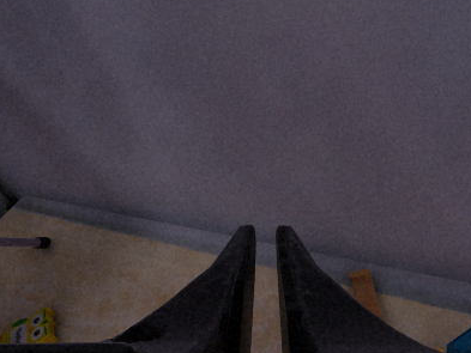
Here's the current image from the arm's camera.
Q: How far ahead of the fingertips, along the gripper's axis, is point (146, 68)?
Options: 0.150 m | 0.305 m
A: 0.305 m
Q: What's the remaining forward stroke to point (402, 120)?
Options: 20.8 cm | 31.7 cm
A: 20.8 cm
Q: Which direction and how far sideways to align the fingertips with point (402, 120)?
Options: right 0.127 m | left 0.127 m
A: right 0.127 m
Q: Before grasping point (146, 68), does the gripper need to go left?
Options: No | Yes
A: Yes
